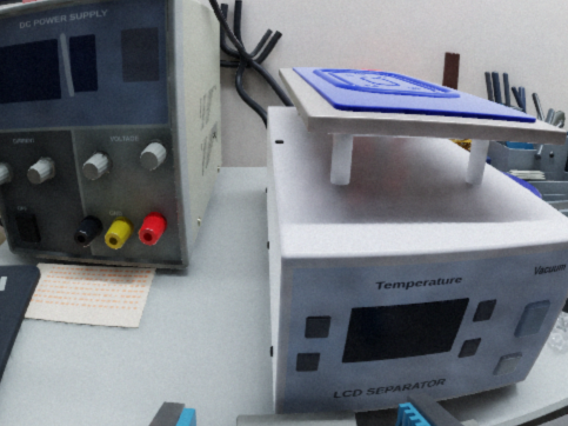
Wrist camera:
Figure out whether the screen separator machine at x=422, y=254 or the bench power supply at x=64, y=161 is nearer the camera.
The screen separator machine
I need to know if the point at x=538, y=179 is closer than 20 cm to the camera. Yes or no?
No
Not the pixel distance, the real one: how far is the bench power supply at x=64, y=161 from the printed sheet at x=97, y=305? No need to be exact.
8 cm
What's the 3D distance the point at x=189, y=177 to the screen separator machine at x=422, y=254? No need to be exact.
14 cm
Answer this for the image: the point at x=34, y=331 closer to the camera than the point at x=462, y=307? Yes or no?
No
